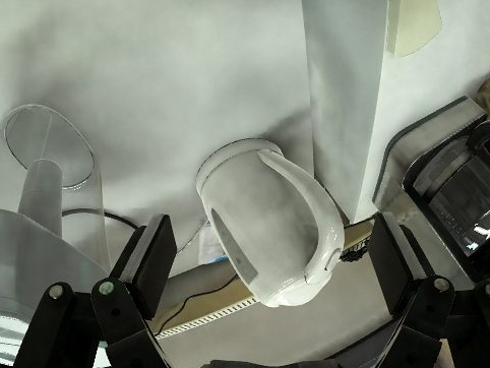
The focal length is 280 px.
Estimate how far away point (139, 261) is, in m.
0.083
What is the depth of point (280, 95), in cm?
40.6
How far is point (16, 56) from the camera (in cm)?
20.2
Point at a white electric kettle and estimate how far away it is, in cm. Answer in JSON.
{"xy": [261, 226], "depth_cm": 34.6}
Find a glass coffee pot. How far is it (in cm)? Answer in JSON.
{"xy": [484, 209], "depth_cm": 28.6}
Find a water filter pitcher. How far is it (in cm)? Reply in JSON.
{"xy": [44, 193], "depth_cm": 18.5}
